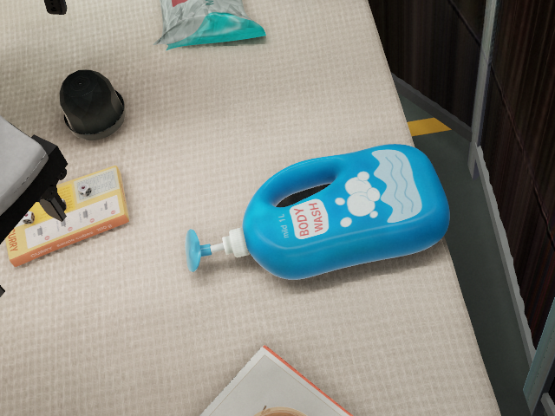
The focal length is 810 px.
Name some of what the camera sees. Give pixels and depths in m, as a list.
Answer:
- black faceted container (83, 114): 1.017 m
- black dish (101, 136): 1.048 m
- blue pump bottle (392, 216): 0.871 m

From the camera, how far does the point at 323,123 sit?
102.8 cm

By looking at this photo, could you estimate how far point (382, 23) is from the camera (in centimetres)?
175.8

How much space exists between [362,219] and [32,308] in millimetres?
394

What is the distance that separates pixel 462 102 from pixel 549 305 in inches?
21.58

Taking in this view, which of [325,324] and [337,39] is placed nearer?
[325,324]

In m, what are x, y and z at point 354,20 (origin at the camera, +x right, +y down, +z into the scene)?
(0.106, -0.259, 1.118)

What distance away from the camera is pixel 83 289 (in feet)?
3.09

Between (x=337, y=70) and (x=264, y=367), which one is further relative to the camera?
(x=337, y=70)

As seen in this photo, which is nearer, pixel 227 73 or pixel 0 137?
pixel 0 137

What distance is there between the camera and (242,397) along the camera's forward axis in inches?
32.09

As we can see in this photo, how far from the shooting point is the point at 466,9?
151.2cm

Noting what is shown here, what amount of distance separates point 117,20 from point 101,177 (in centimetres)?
29.3

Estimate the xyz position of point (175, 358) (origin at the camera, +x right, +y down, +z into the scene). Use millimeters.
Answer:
(-111, 164, 880)

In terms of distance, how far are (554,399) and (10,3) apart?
3.633ft

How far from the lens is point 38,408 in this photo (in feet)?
2.85

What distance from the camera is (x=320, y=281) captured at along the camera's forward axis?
0.91 meters

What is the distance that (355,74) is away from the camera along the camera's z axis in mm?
1065
